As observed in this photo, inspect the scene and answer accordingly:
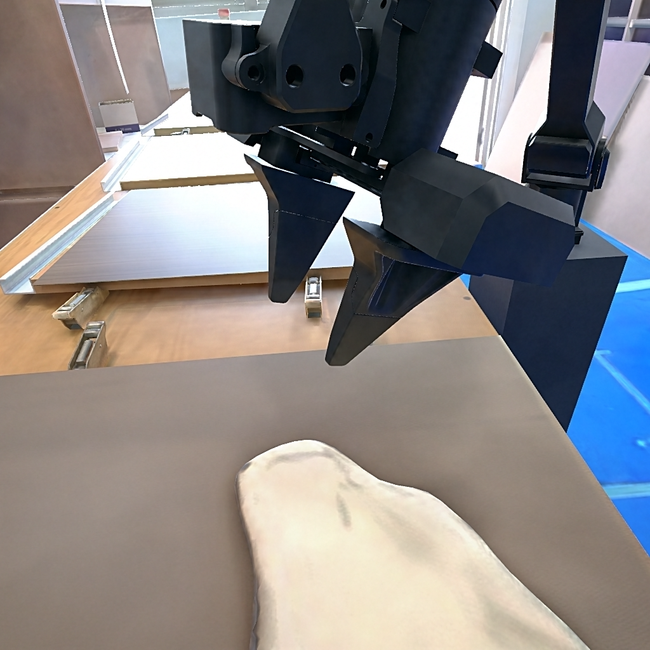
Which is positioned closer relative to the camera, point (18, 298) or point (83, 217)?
point (18, 298)

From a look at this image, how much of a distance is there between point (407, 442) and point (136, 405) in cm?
19.5

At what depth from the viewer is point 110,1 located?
139.3cm

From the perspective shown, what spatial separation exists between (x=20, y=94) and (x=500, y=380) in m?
1.391

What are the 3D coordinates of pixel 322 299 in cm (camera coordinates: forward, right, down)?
(51.8, -0.2, -2.8)

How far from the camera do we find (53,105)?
3.986 feet

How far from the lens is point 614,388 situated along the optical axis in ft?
4.176

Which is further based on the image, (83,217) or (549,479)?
(83,217)

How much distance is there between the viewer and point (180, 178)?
0.872 meters

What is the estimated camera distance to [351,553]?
0.232 metres

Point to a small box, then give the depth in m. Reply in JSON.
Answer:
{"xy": [110, 115], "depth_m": 1.780}

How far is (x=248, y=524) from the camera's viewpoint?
0.823ft

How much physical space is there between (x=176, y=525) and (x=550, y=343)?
1.835 ft

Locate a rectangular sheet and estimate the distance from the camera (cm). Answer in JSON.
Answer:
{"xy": [121, 241], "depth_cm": 60.1}

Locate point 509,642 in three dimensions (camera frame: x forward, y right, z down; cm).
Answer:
(19.8, 7.7, 13.3)

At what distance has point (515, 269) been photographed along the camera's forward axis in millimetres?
150

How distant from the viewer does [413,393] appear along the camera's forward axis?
343mm

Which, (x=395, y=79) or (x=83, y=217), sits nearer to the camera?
(x=395, y=79)

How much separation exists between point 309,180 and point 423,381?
0.588 ft
